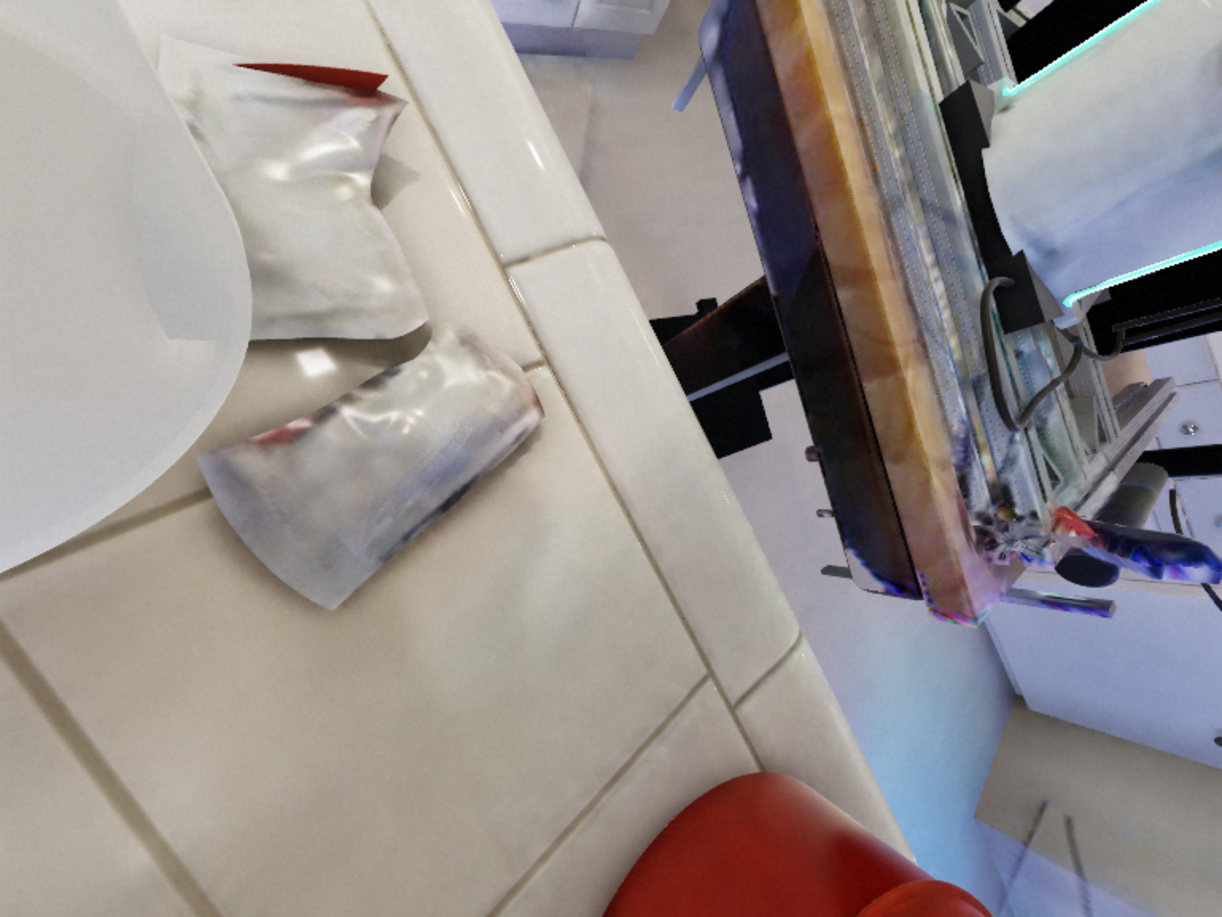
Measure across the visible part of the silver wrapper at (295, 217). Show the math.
Real size ≈ 6.2 cm
Endpoints: (280, 63), (307, 337)
Size in pixels = √((307 − 280)² + (337 − 63)²) = 275 px
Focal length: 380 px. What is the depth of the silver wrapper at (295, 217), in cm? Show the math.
Depth = focal length × real size / size in pixels = 380 × 6.2 / 275 = 8.6 cm
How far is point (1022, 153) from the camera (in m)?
0.239
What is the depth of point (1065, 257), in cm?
24.8
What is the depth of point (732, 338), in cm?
41.7
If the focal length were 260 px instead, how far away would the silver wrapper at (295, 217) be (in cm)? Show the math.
Depth = focal length × real size / size in pixels = 260 × 6.2 / 275 = 5.9 cm
